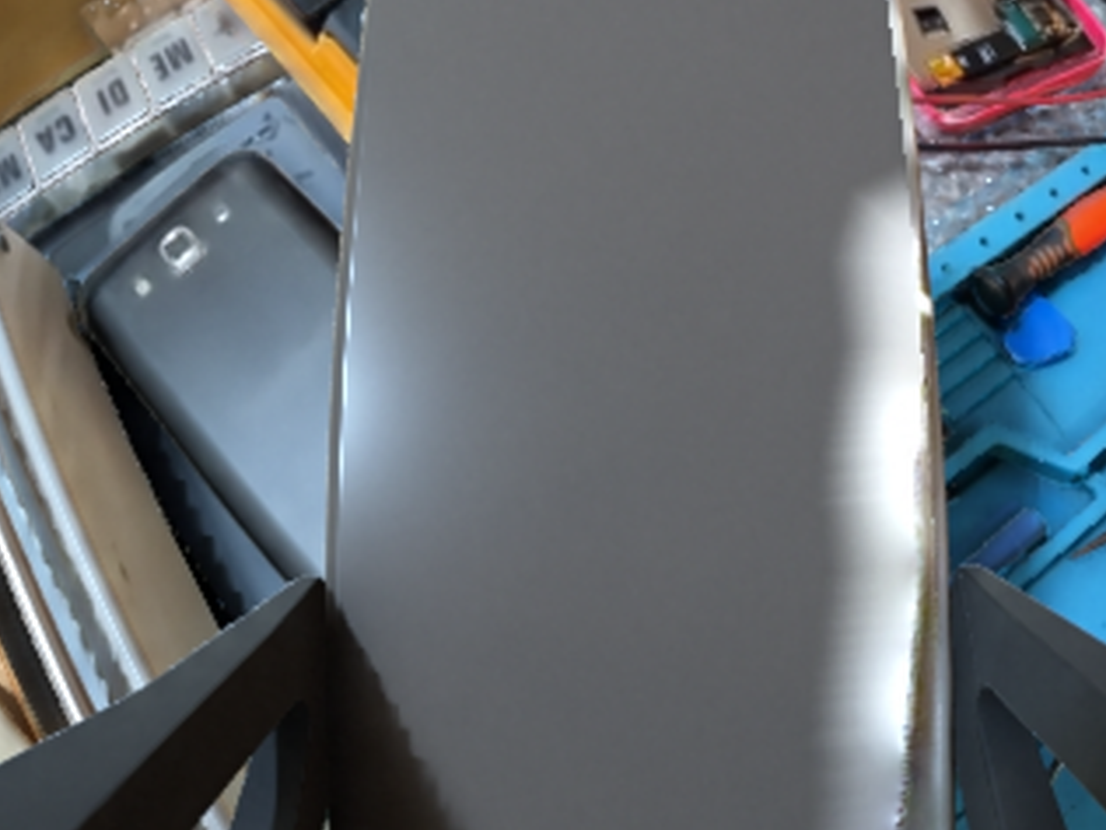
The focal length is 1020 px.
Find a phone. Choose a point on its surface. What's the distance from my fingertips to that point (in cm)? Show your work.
Where the fingertips would meet: pixel (641, 617), depth ≈ 11.6 cm
Phone: pixel (600, 267), depth ≈ 12.0 cm
Forward = object depth − fingertip depth = 12.0 − 11.6 = 0.4 cm
Right of the fingertips ≈ -0.5 cm
Down from the fingertips ≈ -4.1 cm
Distance = √(forward² + right² + down²) = √(0.4² + (-0.5)² + (-4.1)²) = 4.1 cm
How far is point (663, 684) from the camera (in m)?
0.110
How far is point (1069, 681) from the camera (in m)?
0.083
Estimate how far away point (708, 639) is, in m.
0.112
